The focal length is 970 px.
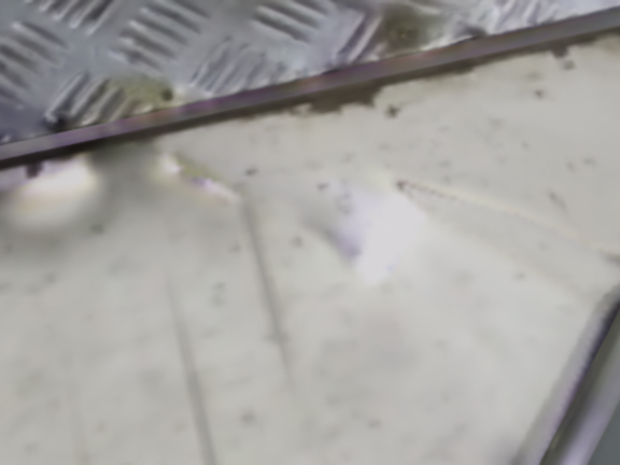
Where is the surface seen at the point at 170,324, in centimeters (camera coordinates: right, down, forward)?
(-5.3, 3.5, 36.9)

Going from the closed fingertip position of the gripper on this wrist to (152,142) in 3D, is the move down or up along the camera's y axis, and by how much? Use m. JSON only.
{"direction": "up", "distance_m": 0.062}

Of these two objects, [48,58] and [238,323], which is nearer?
[238,323]

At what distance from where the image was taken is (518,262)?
1.247 feet

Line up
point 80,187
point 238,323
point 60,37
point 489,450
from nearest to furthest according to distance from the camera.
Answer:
1. point 489,450
2. point 238,323
3. point 80,187
4. point 60,37

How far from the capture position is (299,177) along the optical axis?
1.306 feet

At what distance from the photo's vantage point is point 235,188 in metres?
0.40

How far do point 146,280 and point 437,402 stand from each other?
12.0 centimetres

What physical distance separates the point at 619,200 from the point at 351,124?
0.11 metres

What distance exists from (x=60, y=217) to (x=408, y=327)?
145mm

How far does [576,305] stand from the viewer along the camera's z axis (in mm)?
372

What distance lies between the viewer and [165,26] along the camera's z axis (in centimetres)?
42.8

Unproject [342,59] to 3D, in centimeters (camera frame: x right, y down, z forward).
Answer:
(1.4, -7.5, 42.0)

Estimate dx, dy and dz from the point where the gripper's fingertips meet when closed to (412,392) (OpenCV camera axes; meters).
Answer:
(0.042, 0.034, 0.234)

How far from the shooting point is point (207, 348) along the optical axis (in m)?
0.36

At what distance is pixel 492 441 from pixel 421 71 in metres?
0.16

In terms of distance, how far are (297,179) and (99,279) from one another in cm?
8.9

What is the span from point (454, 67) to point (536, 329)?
0.12 meters

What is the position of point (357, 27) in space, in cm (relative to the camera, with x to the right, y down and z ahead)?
(2.1, -9.0, 42.7)

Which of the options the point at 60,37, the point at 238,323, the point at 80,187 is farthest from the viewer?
the point at 60,37

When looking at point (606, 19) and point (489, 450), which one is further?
point (606, 19)

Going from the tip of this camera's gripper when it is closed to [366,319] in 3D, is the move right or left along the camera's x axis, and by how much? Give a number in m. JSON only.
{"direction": "right", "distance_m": 0.025}

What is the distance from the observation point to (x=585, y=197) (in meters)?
0.39

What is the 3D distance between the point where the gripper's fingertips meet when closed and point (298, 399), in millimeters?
236

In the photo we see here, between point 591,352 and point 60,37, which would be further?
point 60,37

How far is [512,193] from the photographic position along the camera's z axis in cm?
39.4

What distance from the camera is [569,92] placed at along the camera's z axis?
1.365 ft
